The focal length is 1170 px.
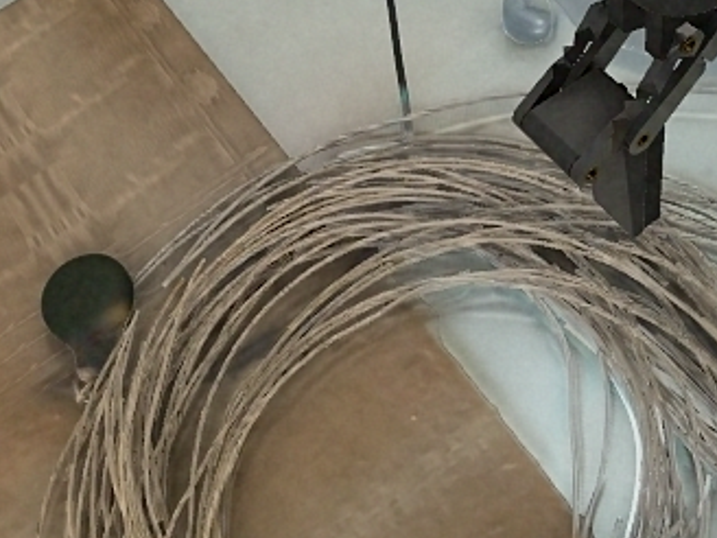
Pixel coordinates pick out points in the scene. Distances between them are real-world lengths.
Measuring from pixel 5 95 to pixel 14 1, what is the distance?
0.08 meters

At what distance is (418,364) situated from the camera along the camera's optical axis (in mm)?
584

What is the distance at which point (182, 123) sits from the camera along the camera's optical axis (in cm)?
69.6

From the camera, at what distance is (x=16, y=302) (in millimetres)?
652

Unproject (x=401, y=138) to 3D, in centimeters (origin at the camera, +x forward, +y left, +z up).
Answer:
(64.3, -2.3, 7.1)

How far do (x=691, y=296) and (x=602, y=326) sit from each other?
4.5 centimetres

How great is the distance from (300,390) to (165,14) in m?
0.29

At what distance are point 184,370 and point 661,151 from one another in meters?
0.29

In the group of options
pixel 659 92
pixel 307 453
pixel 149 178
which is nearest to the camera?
pixel 659 92

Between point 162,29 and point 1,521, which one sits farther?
point 162,29

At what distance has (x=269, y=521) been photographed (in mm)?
557

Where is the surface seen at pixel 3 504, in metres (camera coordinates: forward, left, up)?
(0.590, 0.177, -0.117)

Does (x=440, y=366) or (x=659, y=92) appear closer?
(x=659, y=92)

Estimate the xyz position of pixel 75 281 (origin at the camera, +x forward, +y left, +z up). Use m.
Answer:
(0.625, 0.149, -0.006)

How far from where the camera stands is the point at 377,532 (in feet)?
1.78

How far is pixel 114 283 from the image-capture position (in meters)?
0.62

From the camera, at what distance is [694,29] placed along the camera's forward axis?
0.33 m

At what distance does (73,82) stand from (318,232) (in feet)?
0.68

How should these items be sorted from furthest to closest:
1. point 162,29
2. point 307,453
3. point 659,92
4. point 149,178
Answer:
point 162,29, point 149,178, point 307,453, point 659,92

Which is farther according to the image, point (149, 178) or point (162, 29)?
point (162, 29)

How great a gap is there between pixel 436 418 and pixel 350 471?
0.158 ft

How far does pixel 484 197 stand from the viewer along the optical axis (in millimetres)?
602

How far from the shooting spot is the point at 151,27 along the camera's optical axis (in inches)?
29.22
